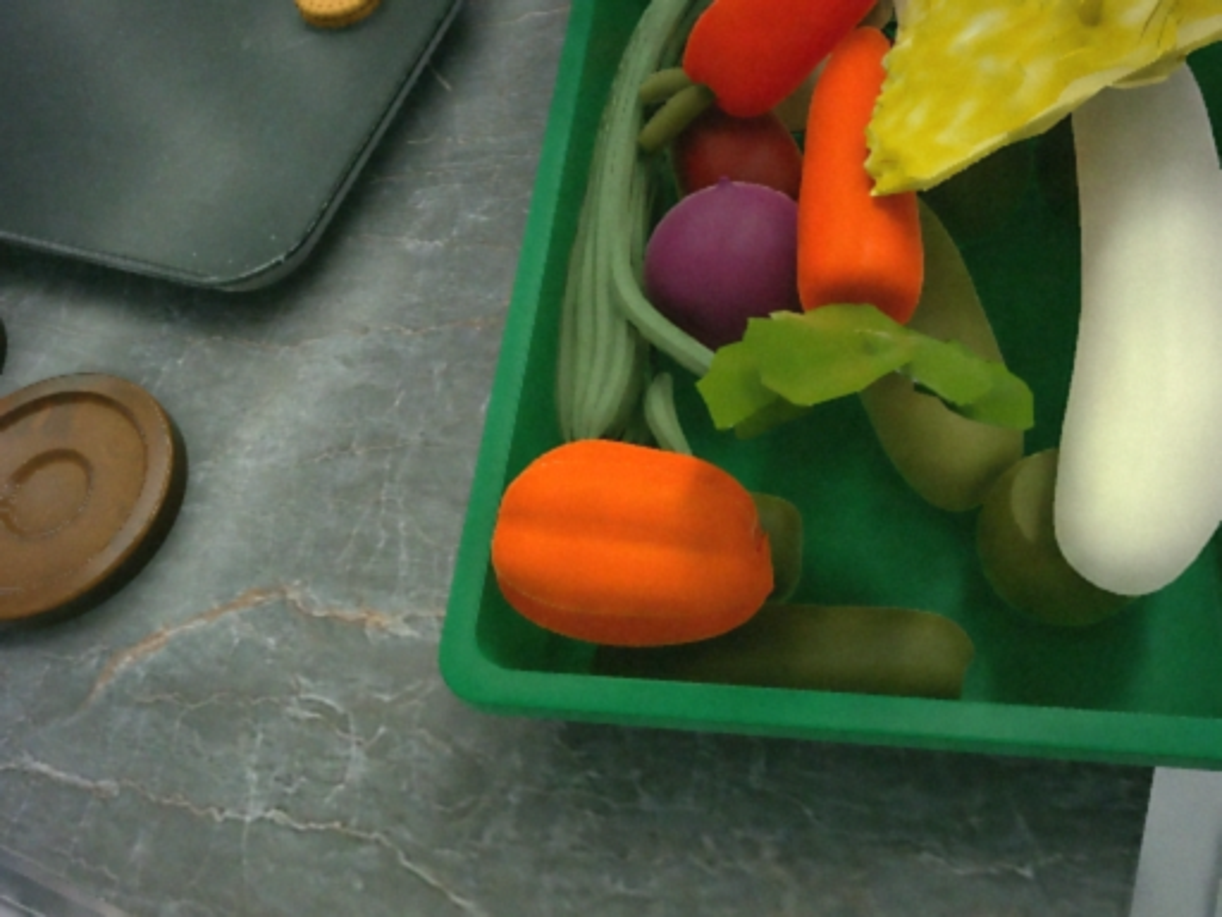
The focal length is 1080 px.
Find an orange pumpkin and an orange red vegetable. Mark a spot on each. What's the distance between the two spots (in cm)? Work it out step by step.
Orange pumpkin: at (664, 552), depth ≈ 29.1 cm
Orange red vegetable: at (733, 53), depth ≈ 37.9 cm
Difference across the image ≈ 17.0 cm
Depth difference = 37.9 - 29.1 = 8.8 cm
Straight-line distance = √(difference across the image² + depth difference²) = √(17.0² + 8.8²) = 19.1 cm
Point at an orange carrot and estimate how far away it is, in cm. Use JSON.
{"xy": [862, 302], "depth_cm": 31.3}
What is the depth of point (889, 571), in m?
0.360
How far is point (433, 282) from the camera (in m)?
0.460
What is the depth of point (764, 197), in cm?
35.4
